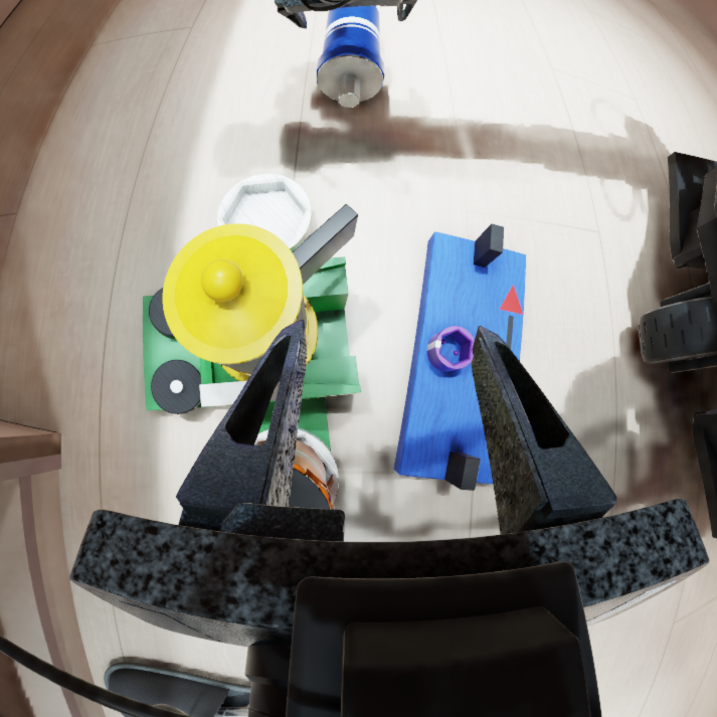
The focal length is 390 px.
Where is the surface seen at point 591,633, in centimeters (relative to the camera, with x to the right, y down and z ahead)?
(31.1, 37.8, 37.3)

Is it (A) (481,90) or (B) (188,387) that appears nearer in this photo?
(B) (188,387)

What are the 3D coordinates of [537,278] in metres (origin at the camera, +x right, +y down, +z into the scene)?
(0.207, -0.090, 0.413)

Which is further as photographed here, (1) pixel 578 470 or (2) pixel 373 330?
(2) pixel 373 330

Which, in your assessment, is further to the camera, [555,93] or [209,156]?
[555,93]

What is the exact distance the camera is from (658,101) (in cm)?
49.3

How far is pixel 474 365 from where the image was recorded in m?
0.123

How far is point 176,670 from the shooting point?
1.038 ft

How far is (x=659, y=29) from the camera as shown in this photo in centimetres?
55.2

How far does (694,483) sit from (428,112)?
649 mm

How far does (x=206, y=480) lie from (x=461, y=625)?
55 millimetres

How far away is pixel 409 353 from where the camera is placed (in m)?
0.389

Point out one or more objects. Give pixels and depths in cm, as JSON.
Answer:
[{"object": "blue tube", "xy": [346, 38], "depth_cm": 34.5}, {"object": "white stopper", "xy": [362, 78], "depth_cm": 37.2}, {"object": "yellow lidded container", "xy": [215, 292], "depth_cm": 16.3}]

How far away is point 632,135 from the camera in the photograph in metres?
0.465

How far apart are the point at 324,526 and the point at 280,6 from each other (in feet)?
1.382

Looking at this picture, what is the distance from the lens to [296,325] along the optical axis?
122 mm

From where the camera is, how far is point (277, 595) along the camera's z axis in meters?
0.048

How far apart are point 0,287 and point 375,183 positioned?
497 millimetres
